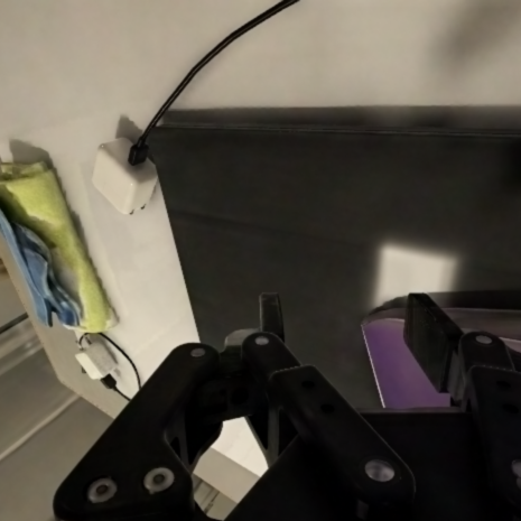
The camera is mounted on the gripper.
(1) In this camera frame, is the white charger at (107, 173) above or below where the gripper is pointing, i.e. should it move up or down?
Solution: up
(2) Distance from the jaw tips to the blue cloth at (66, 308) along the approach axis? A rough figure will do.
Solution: ~30 cm
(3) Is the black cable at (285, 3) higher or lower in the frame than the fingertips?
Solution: higher
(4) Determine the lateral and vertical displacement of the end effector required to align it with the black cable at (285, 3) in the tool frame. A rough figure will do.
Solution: left 2 cm, then up 13 cm
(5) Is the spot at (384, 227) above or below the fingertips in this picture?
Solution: above
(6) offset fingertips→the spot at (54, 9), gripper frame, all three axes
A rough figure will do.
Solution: left 18 cm, then up 15 cm, then forward 20 cm
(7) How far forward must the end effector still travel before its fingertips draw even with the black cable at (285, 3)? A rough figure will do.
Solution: ~9 cm
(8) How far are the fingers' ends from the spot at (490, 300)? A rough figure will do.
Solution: ~9 cm
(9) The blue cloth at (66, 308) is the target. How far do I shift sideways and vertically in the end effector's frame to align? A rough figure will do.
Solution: left 26 cm, then down 14 cm
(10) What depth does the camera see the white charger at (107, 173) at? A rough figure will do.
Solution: ~33 cm
